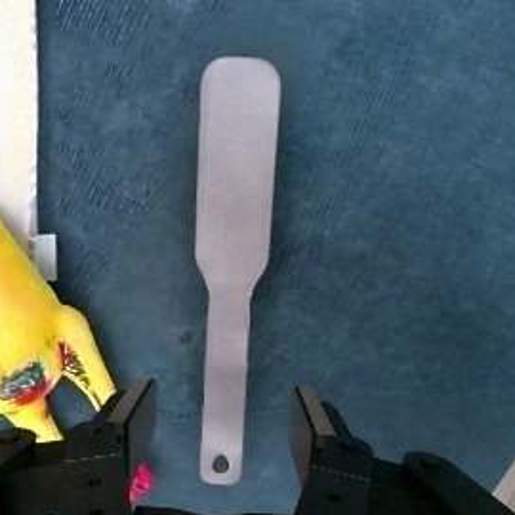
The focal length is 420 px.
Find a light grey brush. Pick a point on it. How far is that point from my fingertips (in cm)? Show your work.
Where the fingertips would meet: pixel (222, 413), depth ~ 14.9 cm
Light grey brush: pixel (239, 195), depth ~ 20.2 cm
Ahead = object depth - fingertip depth = 20.2 - 14.9 = 5.3 cm
Right of the fingertips ~ 0.8 cm
Down from the fingertips ~ -9.1 cm
Total distance = sqrt(ahead**2 + right**2 + down**2) = sqrt(5.3**2 + 0.8**2 + (-9.1)**2) = 10.6 cm
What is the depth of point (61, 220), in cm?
23.7
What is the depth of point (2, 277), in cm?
19.5
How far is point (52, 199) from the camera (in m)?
0.235
